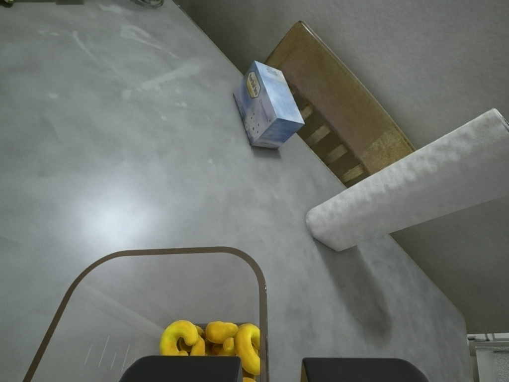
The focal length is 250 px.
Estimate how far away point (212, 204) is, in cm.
35.1
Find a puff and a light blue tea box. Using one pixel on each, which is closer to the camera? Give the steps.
Puff: at (171, 341), depth: about 20.3 cm
Light blue tea box: at (264, 123), depth: about 42.4 cm
Compare the depths: 20.3 < 42.4
Closer to the camera: puff
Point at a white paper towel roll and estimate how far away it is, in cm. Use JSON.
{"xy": [470, 174], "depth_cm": 27.4}
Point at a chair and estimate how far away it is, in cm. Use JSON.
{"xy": [350, 98], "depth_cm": 54.1}
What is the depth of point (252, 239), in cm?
36.2
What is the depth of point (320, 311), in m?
0.373
